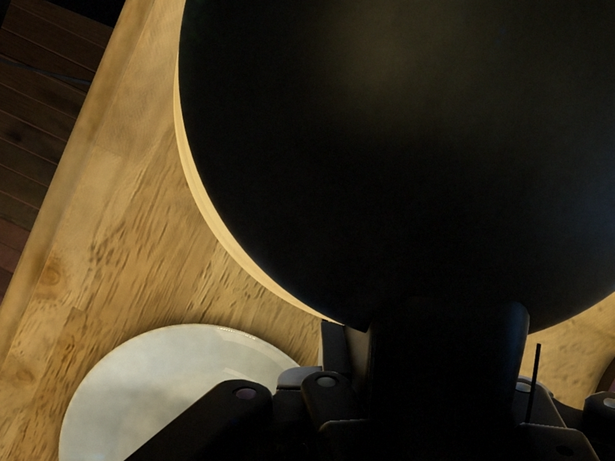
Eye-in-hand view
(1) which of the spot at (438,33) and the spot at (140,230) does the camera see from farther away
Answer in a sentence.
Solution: Of the two, the spot at (438,33) and the spot at (140,230), the farther is the spot at (140,230).
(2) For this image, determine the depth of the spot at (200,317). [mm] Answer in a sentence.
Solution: Seen from the camera, the spot at (200,317) lies at a depth of 329 mm.
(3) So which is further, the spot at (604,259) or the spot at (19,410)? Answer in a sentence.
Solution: Between the spot at (604,259) and the spot at (19,410), the one lying at greater depth is the spot at (19,410).
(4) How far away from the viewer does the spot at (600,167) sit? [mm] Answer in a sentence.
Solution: From the viewpoint of this photo, the spot at (600,167) is 91 mm away.
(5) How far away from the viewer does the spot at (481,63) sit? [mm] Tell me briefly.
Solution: The spot at (481,63) is at a depth of 86 mm.
